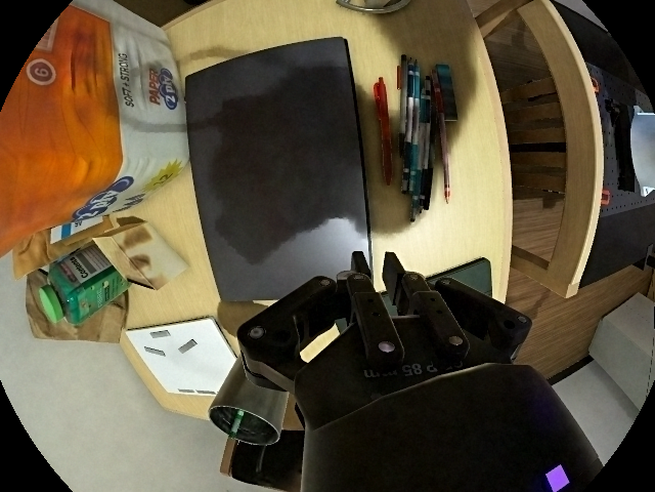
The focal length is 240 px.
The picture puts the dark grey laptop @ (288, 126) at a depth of 27 cm.
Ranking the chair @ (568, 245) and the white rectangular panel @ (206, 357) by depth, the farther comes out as the white rectangular panel.
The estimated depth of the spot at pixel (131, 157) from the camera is 18 cm.
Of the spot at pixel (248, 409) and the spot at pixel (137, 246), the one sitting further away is the spot at pixel (137, 246).
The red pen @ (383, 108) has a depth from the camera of 26 cm.
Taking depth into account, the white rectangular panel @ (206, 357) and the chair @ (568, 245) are 65 cm apart.
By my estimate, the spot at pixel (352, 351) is 8 cm from the camera.
